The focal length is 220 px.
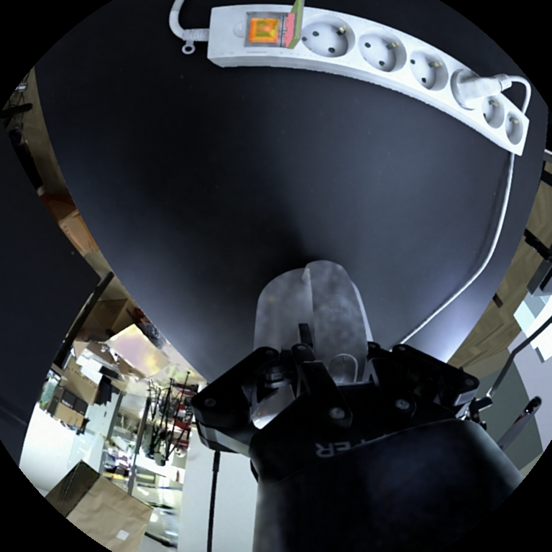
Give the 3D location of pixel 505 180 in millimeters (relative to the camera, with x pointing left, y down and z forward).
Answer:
(-309, -128, 160)

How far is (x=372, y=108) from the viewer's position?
0.15 m

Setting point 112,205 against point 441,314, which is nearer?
point 112,205

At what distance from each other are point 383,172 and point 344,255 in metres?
0.11

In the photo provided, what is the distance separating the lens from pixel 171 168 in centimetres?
19.0

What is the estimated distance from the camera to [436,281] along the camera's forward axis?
0.28 m

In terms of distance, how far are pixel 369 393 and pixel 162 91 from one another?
0.27 metres

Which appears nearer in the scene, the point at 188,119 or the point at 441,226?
the point at 188,119

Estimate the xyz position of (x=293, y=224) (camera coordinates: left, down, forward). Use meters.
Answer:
(-0.019, -0.055, 0.233)

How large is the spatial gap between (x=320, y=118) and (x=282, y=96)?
3.9 cm

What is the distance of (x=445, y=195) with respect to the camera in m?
0.19

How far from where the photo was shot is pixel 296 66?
12.1cm

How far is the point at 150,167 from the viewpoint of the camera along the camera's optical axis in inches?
7.36

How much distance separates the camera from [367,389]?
3.27 inches

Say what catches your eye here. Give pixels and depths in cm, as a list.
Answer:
- power cord [503,210]: 17.2 cm
- white power strip [256,31]: 8.5 cm

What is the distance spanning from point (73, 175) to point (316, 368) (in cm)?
33.8

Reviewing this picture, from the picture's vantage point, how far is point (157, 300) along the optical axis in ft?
1.06
